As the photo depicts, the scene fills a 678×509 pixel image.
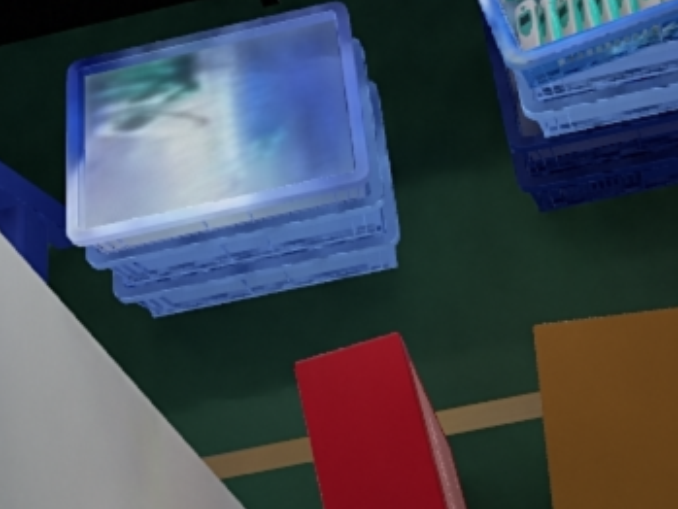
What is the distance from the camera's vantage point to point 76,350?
1.859m

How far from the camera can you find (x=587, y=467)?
2.073 m

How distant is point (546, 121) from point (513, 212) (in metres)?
0.365

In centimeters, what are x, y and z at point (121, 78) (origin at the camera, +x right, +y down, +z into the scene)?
(-42.7, -34.6, 271.6)

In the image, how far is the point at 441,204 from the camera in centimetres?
287.0

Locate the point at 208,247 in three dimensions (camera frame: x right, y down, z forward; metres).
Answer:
(-0.250, -0.014, 2.680)

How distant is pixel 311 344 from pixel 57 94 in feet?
3.085

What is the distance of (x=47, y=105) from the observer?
323.5cm

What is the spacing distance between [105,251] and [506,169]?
2.763 ft

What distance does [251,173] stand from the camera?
2.539 metres

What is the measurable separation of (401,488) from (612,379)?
37.6 centimetres

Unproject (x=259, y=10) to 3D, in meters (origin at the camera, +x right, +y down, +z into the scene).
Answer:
(-0.187, -0.572, 3.228)

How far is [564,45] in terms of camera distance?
2175mm

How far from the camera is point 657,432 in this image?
2.073 meters

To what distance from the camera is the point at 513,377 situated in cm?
265.7

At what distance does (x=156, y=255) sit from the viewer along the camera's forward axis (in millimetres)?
2622
